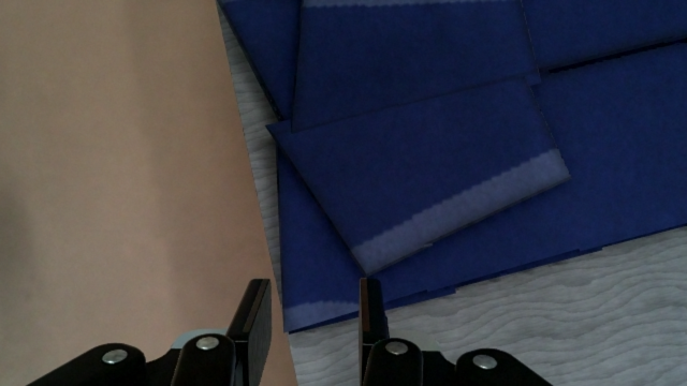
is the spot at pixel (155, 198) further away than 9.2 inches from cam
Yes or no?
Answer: yes
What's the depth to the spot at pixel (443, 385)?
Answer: 0.112 metres
